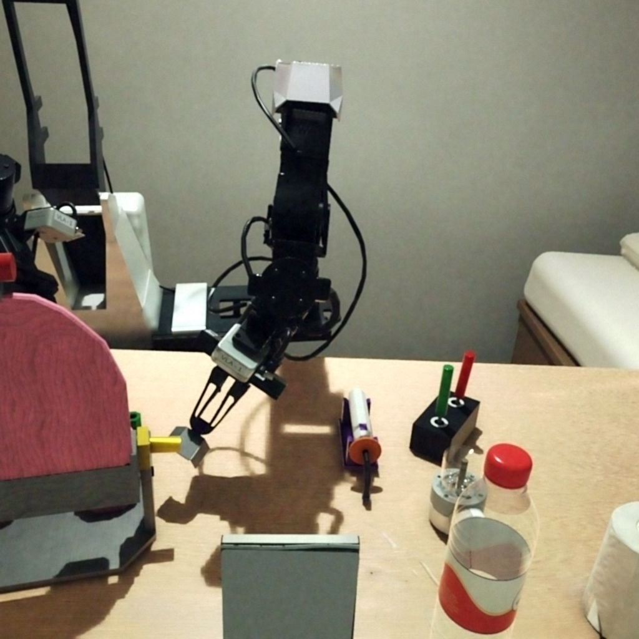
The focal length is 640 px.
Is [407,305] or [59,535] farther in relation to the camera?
[407,305]

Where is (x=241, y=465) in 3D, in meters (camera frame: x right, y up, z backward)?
(-0.090, -0.167, -0.734)

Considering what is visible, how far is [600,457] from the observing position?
78.4 cm

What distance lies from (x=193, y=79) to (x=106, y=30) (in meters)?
0.27

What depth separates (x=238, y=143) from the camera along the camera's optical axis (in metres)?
1.97

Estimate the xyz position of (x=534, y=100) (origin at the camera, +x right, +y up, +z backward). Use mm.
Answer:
(645, 658, -1925)

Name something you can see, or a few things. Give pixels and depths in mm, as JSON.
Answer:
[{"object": "yellow peg", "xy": [169, 444], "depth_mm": 599}]

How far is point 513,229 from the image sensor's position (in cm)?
211.0

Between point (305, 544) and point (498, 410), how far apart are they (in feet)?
1.76

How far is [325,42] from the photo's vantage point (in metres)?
1.84

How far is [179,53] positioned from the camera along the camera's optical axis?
1849 millimetres

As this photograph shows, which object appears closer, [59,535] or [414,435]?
[59,535]

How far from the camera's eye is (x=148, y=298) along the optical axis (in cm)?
103.3

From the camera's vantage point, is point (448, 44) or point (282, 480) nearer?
point (282, 480)

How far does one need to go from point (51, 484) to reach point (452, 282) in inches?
70.74

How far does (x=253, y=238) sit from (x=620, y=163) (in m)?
1.19

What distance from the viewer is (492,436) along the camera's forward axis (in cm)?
81.0

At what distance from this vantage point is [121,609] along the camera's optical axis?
557 mm
